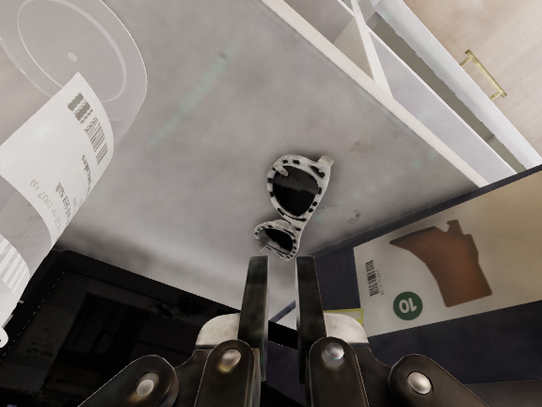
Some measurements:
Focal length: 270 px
- Please verify whether the lens is less than 10 in from the sunglasses at (290, 177). Return JSON.
- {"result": true}
- Which one is closer to the lens, the spot at (181, 216) or the spot at (183, 274), in this image? Return JSON.
- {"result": "spot at (181, 216)"}
- Please compute the straight-line distance between the sunglasses at (290, 177) and the spot at (233, 243). (in inches) Return JSON.
- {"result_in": 4.7}
